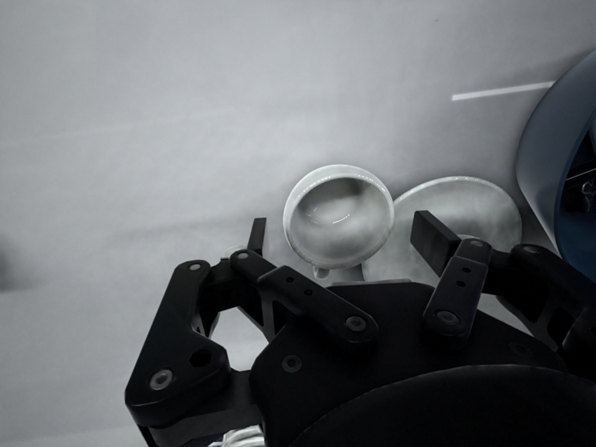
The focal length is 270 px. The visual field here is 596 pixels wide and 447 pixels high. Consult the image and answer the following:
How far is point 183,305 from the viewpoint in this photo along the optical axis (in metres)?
0.089

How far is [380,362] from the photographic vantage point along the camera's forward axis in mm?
71

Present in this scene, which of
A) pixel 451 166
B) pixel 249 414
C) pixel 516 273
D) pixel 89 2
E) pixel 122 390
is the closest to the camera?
pixel 249 414

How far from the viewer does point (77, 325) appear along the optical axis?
0.243 meters

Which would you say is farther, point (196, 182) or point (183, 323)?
point (196, 182)

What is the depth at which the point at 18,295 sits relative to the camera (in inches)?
8.90

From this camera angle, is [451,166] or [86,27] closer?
[86,27]

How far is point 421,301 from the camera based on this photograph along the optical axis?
0.297ft

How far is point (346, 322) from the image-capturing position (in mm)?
76

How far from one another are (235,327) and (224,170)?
0.148 meters

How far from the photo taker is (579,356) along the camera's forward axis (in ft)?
0.244

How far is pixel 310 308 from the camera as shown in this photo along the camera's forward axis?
80 mm

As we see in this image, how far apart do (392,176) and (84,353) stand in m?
0.319

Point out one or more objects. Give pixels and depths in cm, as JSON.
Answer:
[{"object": "small white cup", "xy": [360, 220], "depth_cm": 18.9}]

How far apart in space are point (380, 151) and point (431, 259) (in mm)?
86

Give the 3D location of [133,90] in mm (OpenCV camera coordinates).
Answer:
(-100, -81, 166)

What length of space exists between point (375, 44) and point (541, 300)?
0.157 meters

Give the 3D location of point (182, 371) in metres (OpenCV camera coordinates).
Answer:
(-0.029, 0.037, 0.068)
